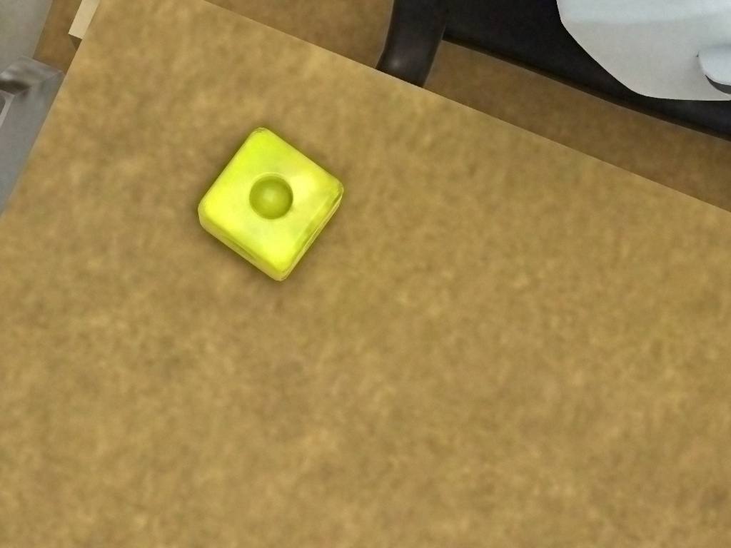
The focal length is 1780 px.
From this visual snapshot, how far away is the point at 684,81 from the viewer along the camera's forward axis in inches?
16.24

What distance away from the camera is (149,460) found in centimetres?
58.0

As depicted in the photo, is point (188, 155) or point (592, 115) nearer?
point (188, 155)

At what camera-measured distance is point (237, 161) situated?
55.8cm

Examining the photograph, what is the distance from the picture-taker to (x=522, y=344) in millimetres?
592

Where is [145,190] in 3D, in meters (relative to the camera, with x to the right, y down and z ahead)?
(-0.073, -0.028, 0.590)

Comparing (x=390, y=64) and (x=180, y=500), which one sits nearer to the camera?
(x=180, y=500)

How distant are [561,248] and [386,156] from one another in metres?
0.066

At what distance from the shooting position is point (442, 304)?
0.592 meters

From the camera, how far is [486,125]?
23.64 inches

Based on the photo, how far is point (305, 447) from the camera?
22.97 inches

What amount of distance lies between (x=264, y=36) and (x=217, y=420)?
12.9 cm

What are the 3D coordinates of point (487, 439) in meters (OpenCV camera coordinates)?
(0.040, 0.055, 0.588)

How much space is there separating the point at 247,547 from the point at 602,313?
0.141 meters

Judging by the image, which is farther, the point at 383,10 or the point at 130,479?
the point at 383,10

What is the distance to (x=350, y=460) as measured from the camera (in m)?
0.584

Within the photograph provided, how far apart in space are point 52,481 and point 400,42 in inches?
8.38

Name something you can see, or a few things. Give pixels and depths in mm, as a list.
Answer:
- yellow block (291, 191): 559 mm
